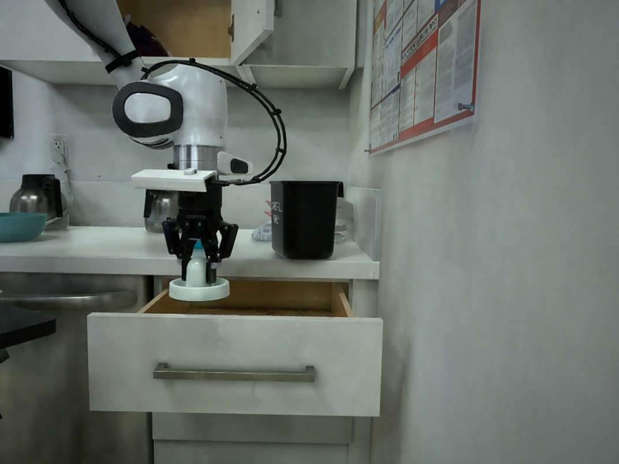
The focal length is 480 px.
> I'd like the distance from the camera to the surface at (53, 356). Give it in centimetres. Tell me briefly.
About 103.2 cm.
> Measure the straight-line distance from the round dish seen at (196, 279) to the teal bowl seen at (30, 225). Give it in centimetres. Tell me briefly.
approx 64.1 cm
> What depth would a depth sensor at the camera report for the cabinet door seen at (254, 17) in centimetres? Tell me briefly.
Around 104.4 cm.
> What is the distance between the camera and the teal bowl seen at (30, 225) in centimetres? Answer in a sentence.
It's roughly 116.9 cm from the lens.
